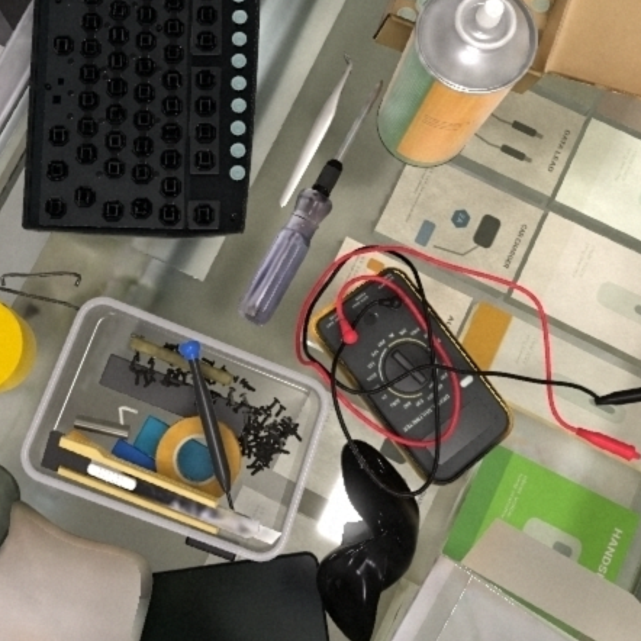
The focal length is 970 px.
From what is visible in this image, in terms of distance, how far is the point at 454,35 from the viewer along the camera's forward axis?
19.02 inches

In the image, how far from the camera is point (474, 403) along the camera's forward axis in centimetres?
60.7

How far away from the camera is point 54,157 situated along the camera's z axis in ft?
2.060

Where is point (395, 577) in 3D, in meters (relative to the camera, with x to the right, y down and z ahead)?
(0.044, 0.154, 0.605)

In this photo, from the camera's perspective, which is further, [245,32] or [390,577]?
[245,32]

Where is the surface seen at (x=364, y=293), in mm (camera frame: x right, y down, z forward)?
(27, -18, 611)

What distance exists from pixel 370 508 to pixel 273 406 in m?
0.086

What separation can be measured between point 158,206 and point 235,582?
241 millimetres

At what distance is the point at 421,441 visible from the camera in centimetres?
60.3

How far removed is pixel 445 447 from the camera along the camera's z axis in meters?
0.603

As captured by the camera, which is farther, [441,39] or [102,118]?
[102,118]

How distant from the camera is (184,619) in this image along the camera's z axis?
1.977 ft

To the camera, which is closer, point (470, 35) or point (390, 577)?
point (470, 35)

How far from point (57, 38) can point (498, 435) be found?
38.9 cm

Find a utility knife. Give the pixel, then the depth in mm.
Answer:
[71,463], 599 mm

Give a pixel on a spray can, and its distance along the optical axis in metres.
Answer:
(477,26), 0.481 metres

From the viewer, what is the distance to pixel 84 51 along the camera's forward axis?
0.636m

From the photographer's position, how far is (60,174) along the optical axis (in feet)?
2.050

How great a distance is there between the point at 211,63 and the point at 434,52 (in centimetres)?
20.6
